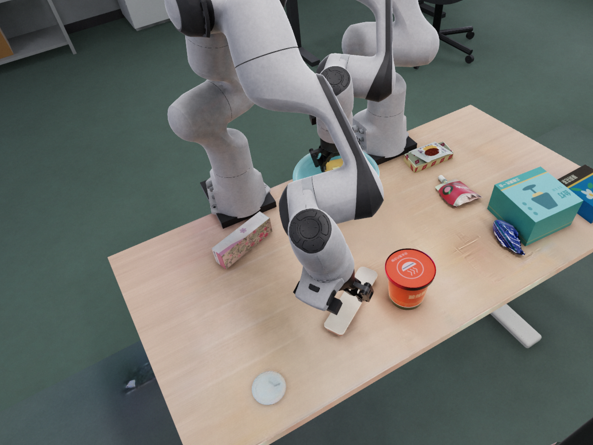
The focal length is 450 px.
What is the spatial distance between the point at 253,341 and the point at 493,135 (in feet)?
3.338

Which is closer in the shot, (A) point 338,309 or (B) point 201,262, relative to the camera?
(A) point 338,309

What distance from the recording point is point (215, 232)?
1.274 m

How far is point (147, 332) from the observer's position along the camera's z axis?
3.514 ft

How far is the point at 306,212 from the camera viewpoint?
710 millimetres

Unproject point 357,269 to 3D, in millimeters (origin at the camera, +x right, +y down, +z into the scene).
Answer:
(156, 121, 1138)

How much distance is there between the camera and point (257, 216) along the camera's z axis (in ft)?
4.008

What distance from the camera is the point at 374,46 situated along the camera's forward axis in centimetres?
116.4

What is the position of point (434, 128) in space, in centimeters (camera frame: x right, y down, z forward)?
(46.7, -31.8, 150.8)

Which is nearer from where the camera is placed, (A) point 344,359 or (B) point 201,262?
(A) point 344,359

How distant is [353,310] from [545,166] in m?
0.776

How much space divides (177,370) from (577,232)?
105.3 centimetres

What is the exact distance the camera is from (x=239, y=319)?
3.513ft

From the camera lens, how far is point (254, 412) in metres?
0.917

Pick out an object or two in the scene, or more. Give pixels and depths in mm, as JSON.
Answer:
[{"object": "red pouch", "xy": [457, 195], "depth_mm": 1249}, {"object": "white round disc", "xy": [275, 387], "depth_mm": 947}, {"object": "teal box", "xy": [534, 236], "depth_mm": 1119}, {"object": "white snack packet", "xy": [439, 152], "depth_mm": 1368}, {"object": "red diamond patterned box", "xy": [417, 167], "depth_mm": 1353}]

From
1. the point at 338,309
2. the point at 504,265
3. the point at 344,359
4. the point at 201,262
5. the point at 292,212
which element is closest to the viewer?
the point at 292,212

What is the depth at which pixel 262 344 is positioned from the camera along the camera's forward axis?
1022 mm

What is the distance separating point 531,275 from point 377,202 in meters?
0.558
